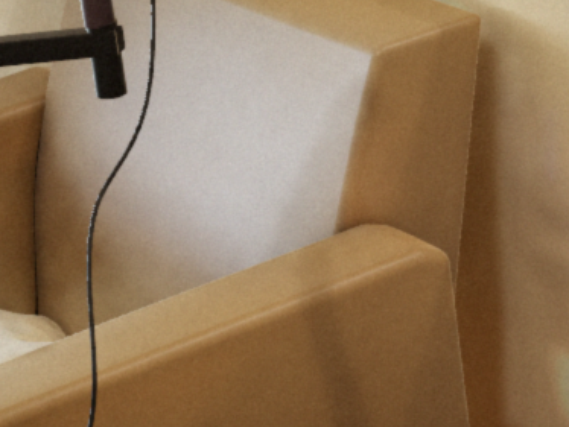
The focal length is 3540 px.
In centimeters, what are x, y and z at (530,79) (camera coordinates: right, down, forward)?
(23.2, -12.6, 333.7)

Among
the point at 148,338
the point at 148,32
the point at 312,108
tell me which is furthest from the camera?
the point at 148,32

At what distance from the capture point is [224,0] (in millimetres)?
3489

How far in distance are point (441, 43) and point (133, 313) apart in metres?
0.396

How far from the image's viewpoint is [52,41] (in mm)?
2463

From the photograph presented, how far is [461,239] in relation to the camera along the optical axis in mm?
3543

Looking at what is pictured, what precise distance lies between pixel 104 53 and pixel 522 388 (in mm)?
1156

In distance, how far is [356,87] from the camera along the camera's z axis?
10.804 ft

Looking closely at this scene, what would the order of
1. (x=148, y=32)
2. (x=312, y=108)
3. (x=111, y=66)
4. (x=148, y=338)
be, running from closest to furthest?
1. (x=111, y=66)
2. (x=148, y=338)
3. (x=312, y=108)
4. (x=148, y=32)

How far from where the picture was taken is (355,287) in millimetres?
3202

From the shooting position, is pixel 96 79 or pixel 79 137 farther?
pixel 79 137

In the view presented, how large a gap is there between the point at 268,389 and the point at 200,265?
0.312 metres

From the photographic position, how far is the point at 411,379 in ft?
10.701

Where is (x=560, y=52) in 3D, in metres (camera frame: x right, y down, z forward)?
(0.255, -0.149, 3.275)

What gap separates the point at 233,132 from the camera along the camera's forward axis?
3.429 m

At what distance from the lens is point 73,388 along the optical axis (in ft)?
10.074

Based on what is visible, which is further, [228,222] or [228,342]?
[228,222]

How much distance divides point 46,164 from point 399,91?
0.572 meters

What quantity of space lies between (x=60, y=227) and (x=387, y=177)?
1.705 ft

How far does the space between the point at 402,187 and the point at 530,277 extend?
194mm

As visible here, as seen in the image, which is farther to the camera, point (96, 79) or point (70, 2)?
point (70, 2)

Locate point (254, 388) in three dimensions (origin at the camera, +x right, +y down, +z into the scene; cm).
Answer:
(-2.7, 15.7, 316.9)

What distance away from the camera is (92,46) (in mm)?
2463
